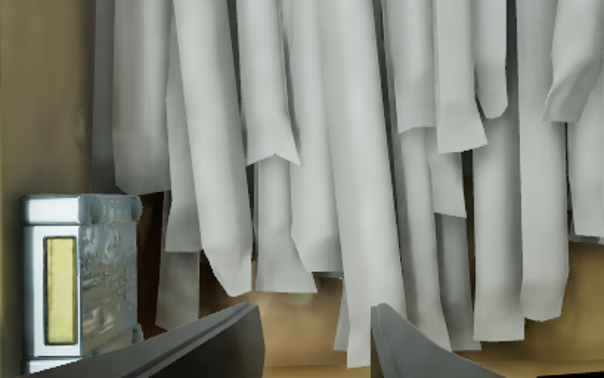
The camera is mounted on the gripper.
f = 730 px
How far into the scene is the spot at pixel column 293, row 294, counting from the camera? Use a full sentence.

The range from the camera to the spot at pixel column 293, row 294 is 23.2cm.

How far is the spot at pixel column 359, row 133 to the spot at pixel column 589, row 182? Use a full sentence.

Measured point to point, the spot at pixel column 359, row 133 and the spot at pixel column 589, row 182 are 6.8cm apart.

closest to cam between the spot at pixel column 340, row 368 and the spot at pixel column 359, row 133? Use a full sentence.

Comparing the spot at pixel column 340, row 368 and the spot at pixel column 359, row 133, the smaller distance from the camera belongs to the spot at pixel column 359, row 133.

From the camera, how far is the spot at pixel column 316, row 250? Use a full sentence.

The spot at pixel column 316, row 250 sits 20.6cm from the camera.

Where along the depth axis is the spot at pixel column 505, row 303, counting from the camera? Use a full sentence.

From where the picture was taken, the spot at pixel column 505, row 303 is about 21.1cm away.

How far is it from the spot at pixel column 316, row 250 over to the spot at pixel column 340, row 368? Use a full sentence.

The 3D distance between the spot at pixel column 316, row 250 and the spot at pixel column 340, row 368 comes to 4.4cm.

